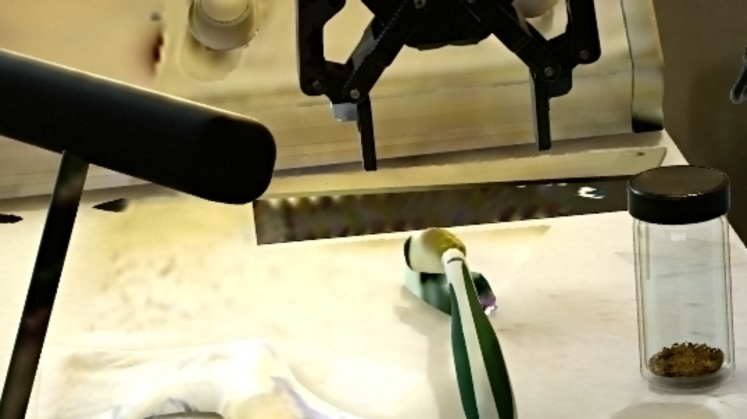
Query: How far is the white cloth @ (147, 380) from me, looking through this camera? A rough figure will do.
Result: 6ft
Query: narrower than 0.07ft, the clear cylindrical container @ (668, 350)? Return a boolean.
Result: False
